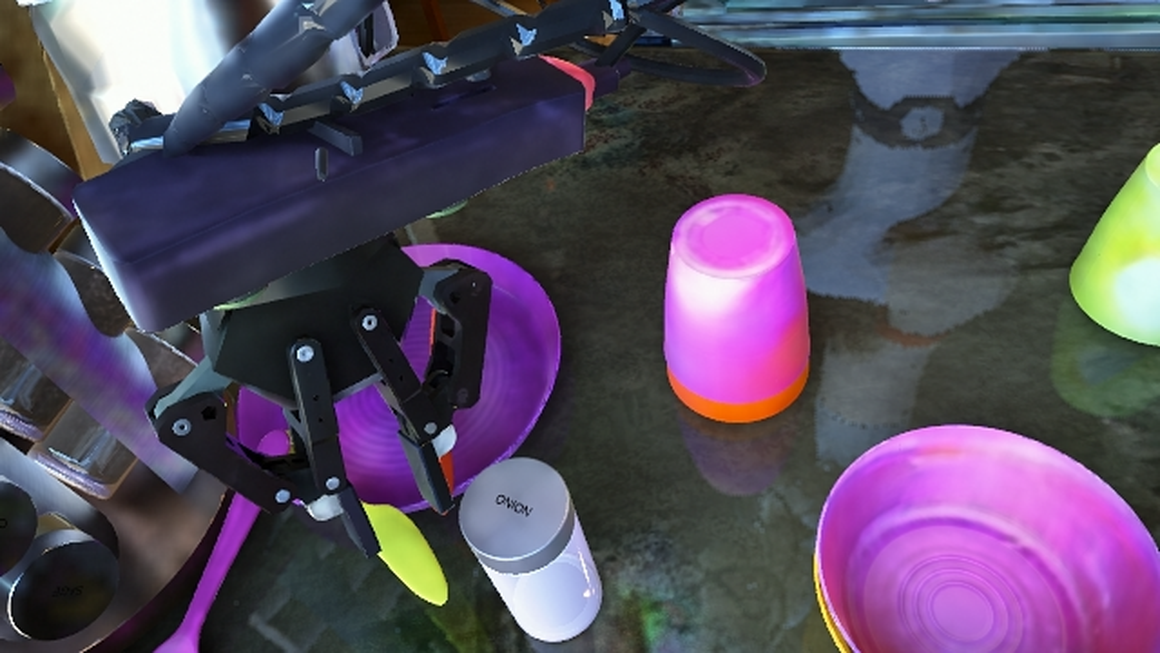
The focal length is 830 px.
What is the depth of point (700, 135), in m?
0.58
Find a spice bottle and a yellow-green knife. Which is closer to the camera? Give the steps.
Spice bottle: at (537, 610), depth ≈ 34.3 cm
Yellow-green knife: at (405, 534), depth ≈ 38.4 cm
Compare the depths: 34.3 < 38.4
Answer: spice bottle
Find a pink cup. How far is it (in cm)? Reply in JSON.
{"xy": [758, 291], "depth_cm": 36.5}
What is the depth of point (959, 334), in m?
0.44
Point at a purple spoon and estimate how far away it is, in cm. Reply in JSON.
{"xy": [202, 603], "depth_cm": 39.5}
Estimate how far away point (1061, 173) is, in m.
0.50
